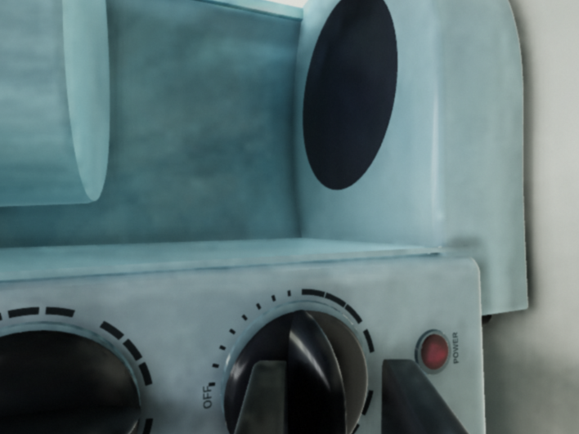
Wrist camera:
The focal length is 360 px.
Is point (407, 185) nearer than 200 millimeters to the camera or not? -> Yep
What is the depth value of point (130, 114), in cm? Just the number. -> 18.8
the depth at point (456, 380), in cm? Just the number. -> 10.5
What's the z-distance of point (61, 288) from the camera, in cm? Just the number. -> 7.3
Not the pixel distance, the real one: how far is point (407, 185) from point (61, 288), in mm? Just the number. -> 101
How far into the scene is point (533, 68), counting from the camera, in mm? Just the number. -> 123
